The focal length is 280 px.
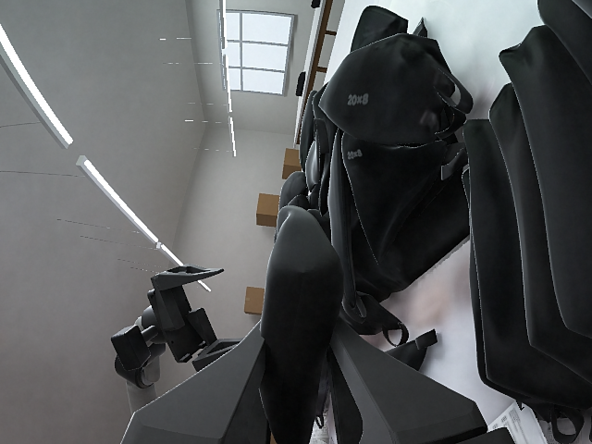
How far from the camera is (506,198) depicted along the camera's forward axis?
0.414ft

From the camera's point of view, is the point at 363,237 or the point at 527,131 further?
the point at 363,237

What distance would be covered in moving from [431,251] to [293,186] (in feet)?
1.367

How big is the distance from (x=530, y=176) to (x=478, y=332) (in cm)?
10.6

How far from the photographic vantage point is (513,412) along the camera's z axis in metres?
0.121

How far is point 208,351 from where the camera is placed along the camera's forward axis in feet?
1.038

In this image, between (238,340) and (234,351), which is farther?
(238,340)

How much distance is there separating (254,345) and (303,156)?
2.026 feet

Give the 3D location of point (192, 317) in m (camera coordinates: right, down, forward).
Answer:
(-0.140, 0.130, 0.347)

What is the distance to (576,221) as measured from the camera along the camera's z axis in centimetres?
5.6

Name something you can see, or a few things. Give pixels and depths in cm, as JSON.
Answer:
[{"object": "black pouch", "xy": [292, 264], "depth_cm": 8.4}]

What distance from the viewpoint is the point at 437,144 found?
0.221 m

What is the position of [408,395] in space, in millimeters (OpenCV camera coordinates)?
(22, 34, 45)

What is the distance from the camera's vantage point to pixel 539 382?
0.272 ft

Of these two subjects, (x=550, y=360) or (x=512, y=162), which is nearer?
(x=550, y=360)

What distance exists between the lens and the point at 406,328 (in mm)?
306

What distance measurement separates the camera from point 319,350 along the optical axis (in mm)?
81

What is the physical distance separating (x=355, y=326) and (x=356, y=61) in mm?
357
